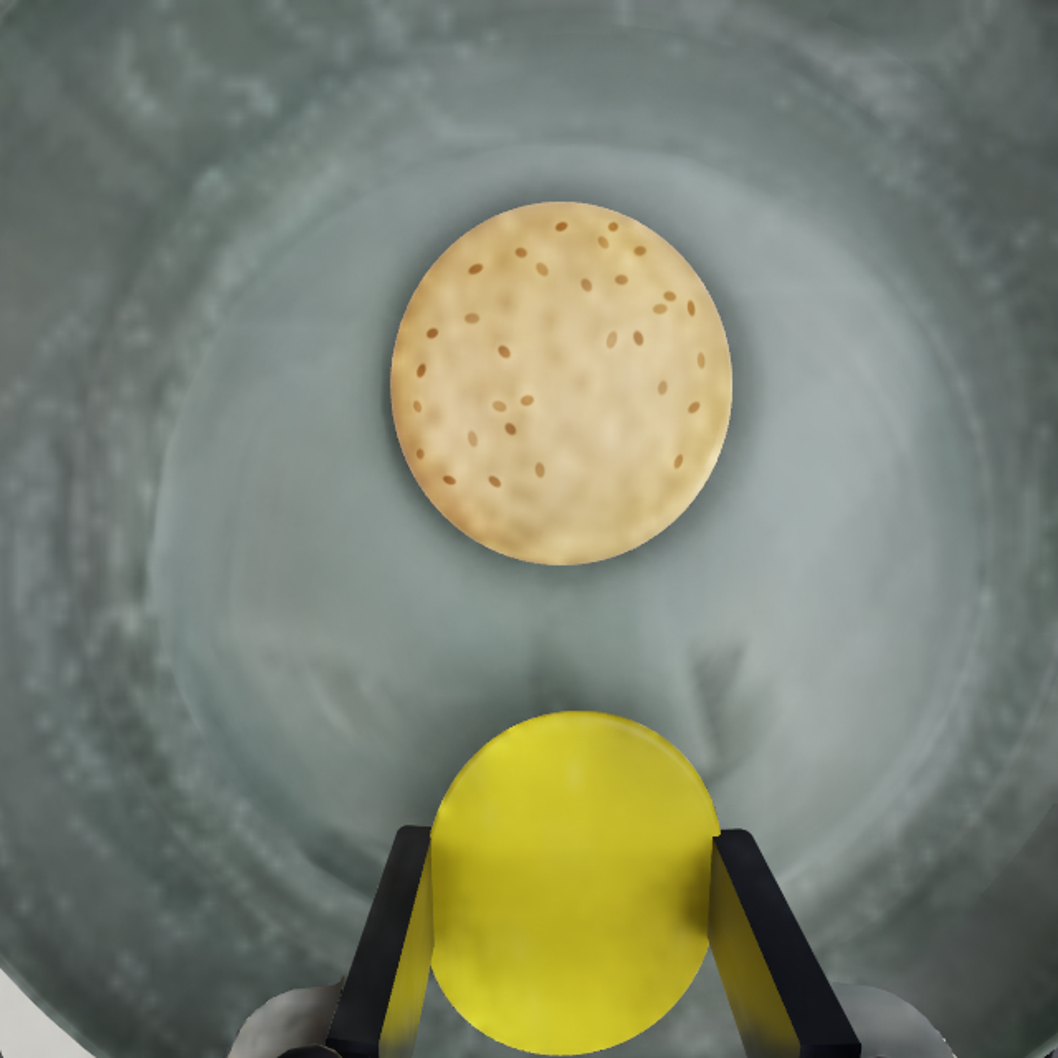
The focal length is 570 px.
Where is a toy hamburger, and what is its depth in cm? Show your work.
Position in the image: (609, 405)
Endpoints: (436, 259), (685, 509)
Apparent size = √((685 - 436)² + (509 - 259)²) = 353 px
Actual size ≈ 6.3 cm
Distance = focal length × actual size / apparent size = 570 × 6.3 / 353 = 10.2 cm
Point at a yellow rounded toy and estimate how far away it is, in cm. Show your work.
Position in the image: (595, 850)
Endpoints: (431, 883), (709, 883)
Apparent size = 709 - 431 = 278 px
Actual size ≈ 5.0 cm
Distance = focal length × actual size / apparent size = 570 × 5.0 / 278 = 10.3 cm
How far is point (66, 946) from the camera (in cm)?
11.4
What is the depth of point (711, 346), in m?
0.100
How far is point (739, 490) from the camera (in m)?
0.121
